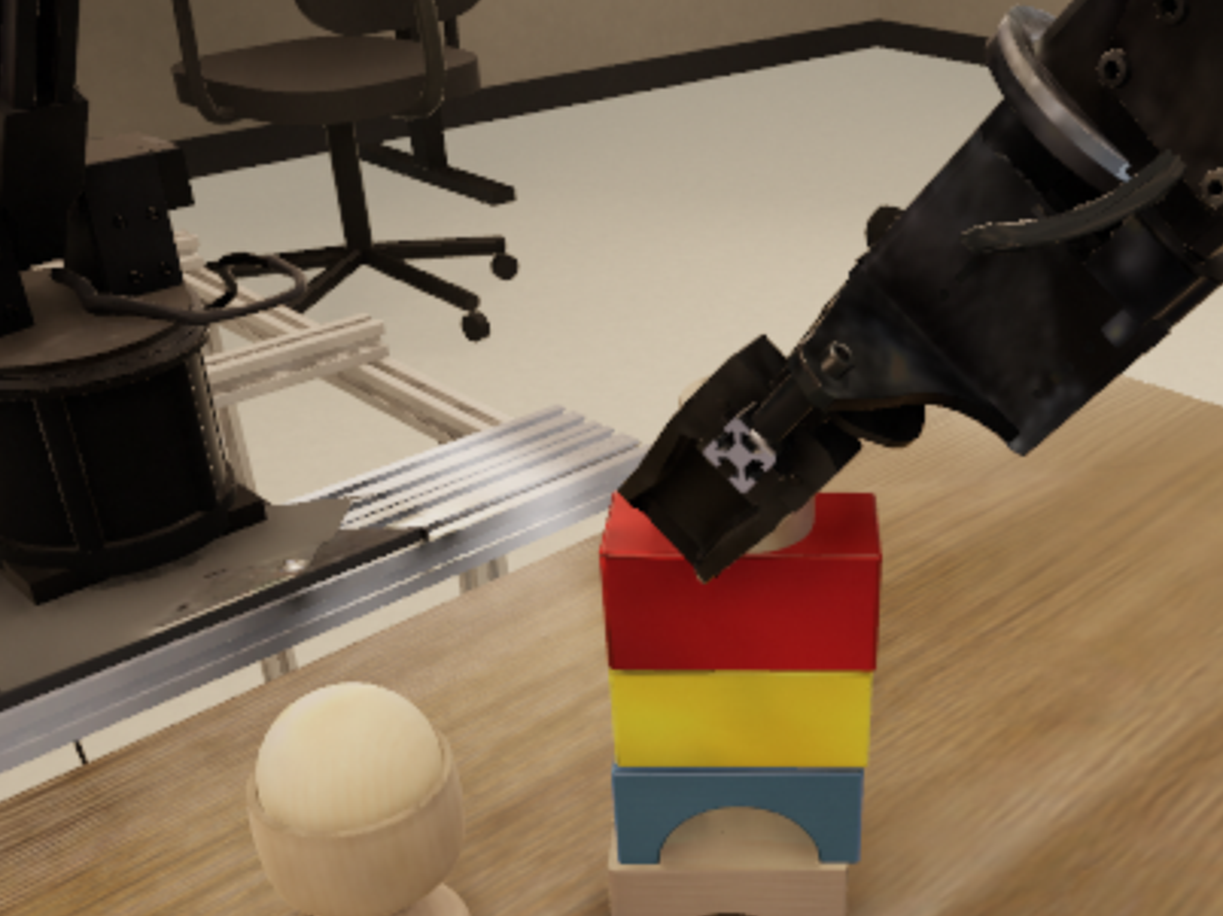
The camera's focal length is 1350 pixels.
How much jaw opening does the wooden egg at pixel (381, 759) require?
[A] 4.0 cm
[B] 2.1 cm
[A] 4.0 cm
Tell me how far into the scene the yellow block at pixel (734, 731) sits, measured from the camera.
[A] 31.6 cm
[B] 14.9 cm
[A] 31.6 cm
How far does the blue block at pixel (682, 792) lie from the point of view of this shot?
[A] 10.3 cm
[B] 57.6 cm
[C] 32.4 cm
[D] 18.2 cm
[C] 32.4 cm
